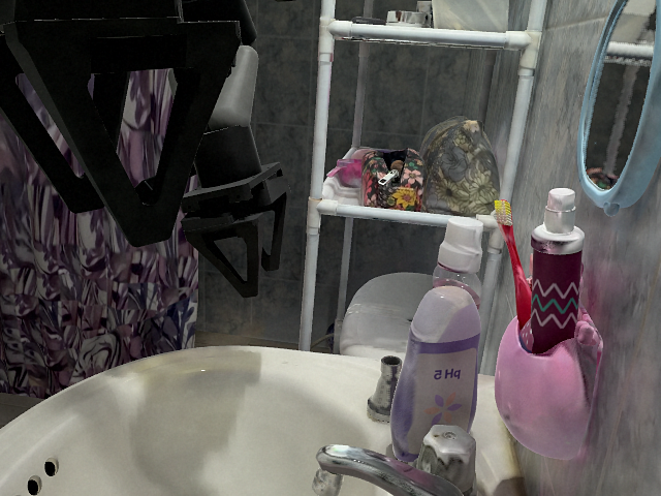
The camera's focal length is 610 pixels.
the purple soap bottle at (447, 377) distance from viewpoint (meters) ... 0.52
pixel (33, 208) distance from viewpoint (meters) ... 1.66
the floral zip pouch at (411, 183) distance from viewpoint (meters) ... 0.79
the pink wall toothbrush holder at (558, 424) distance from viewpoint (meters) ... 0.37
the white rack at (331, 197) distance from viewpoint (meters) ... 0.86
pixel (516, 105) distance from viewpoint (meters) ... 0.71
